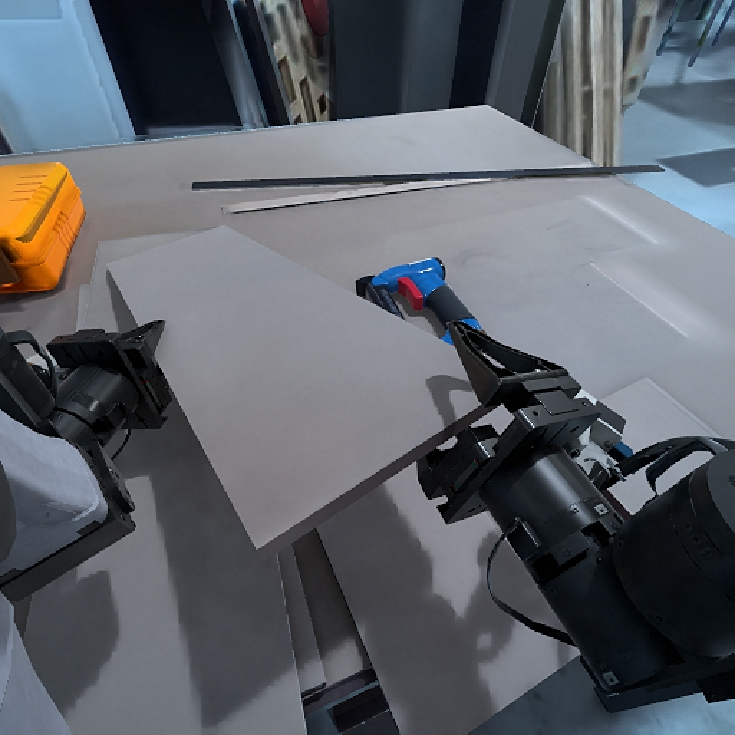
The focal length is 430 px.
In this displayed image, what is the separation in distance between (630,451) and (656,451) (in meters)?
0.029

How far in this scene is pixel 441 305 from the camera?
0.610 metres

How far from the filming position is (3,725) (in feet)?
0.241

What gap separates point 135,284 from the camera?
56.7cm

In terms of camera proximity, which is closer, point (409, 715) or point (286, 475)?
point (286, 475)

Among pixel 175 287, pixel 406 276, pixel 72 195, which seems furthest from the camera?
pixel 72 195

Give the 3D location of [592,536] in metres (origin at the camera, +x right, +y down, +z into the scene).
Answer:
(0.114, 0.085, 0.220)

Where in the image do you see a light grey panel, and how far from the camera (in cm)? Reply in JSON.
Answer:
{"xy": [358, 388], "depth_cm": 32.2}

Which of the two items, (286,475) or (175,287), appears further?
(175,287)

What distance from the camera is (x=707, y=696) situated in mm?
210

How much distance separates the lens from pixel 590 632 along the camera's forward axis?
0.654 ft

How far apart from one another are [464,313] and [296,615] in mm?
408

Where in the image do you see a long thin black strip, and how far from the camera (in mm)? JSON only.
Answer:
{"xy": [326, 178], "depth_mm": 946}

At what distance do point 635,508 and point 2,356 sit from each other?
53.3 centimetres

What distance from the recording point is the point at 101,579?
0.365m

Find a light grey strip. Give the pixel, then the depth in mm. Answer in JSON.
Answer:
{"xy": [385, 188], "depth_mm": 921}

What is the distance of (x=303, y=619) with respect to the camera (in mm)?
358

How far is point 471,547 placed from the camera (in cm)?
40.0

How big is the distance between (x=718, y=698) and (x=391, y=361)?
0.258m

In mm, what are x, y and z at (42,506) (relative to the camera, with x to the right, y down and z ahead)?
(-145, 62, 193)
